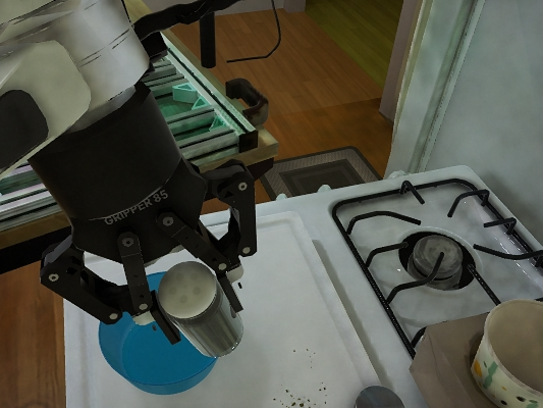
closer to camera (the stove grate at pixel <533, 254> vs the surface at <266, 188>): The stove grate at pixel <533, 254>
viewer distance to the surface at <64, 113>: 21.1 cm
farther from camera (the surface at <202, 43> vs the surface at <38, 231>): The surface at <202, 43>
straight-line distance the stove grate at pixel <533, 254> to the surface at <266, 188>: 153.8 cm
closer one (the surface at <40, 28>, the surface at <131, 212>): The surface at <40, 28>
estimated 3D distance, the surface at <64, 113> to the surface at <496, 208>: 66.3 cm
